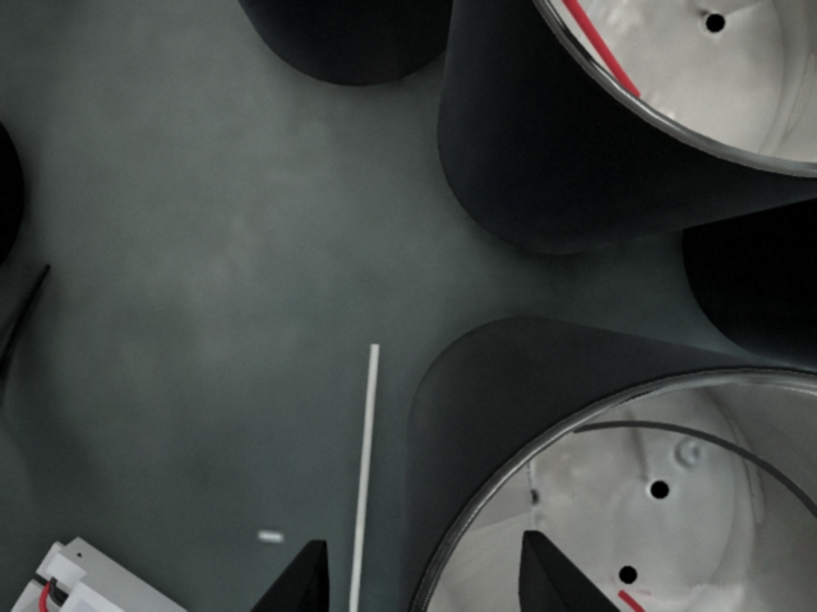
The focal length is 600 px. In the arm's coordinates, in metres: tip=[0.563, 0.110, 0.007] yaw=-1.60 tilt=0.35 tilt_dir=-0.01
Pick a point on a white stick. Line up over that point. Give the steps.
White stick: at (370, 380)
Going straight down, the gripper lands at: (420, 464)
Gap right in the picture ≈ -0.018 m
Gap up in the picture ≈ 0.013 m
Picture right, in the arm's axes = (cos(yaw), sin(yaw)) = (cos(-1.60), sin(-1.60)) = (-0.029, -1.000)
Picture up, in the arm's axes = (-sin(yaw), cos(yaw)) = (1.000, -0.029)
Move = gap right × picture right + gap up × picture up = -0.018 × (-0.029, -1.000) + 0.013 × (1.000, -0.029) = (0.014, 0.018) m
Target = tip + move = (0.563, 0.110) + (0.014, 0.018) = (0.577, 0.128) m
Length of the move = √(0.014² + 0.018²) = 0.023 m
Lined up before moving (within 0.02 m)? 0.023 ≥ 0.02, so no
